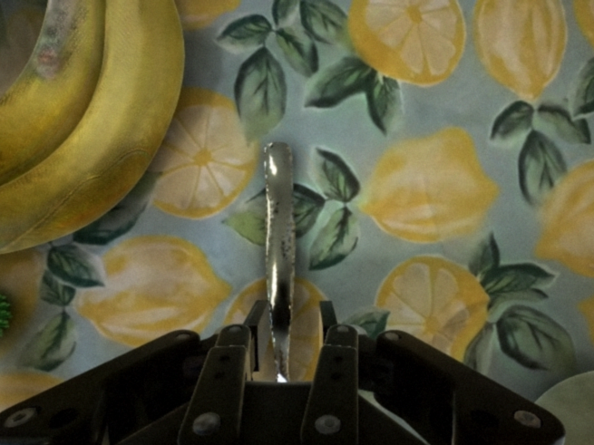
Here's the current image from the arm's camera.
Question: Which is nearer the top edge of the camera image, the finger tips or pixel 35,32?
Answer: Pixel 35,32.

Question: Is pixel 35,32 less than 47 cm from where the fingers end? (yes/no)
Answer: Yes.

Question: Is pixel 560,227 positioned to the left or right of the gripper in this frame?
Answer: Right.

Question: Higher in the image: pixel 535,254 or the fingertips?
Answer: Pixel 535,254.

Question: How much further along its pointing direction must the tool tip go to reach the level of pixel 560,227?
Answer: 0.035 m.

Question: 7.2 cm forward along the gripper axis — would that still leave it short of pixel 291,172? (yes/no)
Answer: No.

